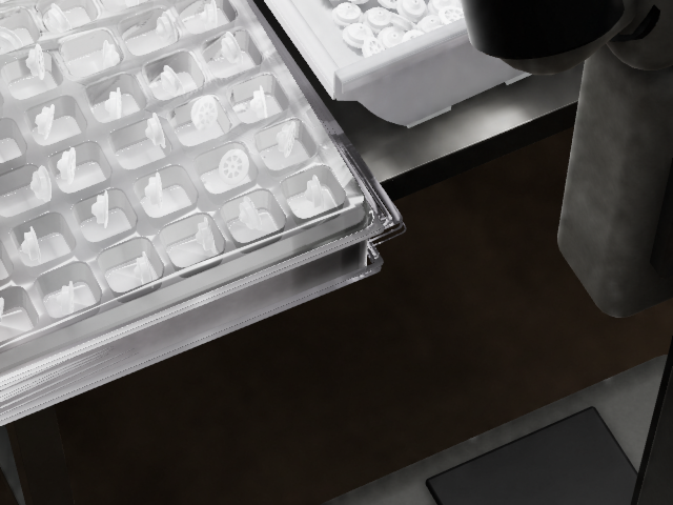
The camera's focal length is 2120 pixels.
Q1. How far off is the spot at <241, 498> from whoever took this picture?
Options: 5.06 meters | 2.38 meters | 1.12 meters
A1. 2.38 meters

Q2. What's the distance to the spot at <609, 446> from the camera position?
Options: 8.67 meters | 2.17 meters | 4.34 meters | 1.09 meters
A2. 2.17 meters

Q3. camera distance: the spot at <650, 81> less than the spot at <658, 500>?
Options: Yes | No
A3. Yes

Q4. The spot at <643, 296> further away than the spot at <379, 469>?
Options: Yes | No
A4. No

Q5. Find the real distance, not the image one, between the spot at <658, 500> and the spot at <609, 446>.
Options: 0.97 meters | 0.23 meters | 0.47 meters | 0.11 meters
A5. 0.47 meters

Q6. How far does the spot at <7, 475> lie from the point of view of this shot?
Options: 1.10 meters | 2.17 meters
A6. 2.17 meters

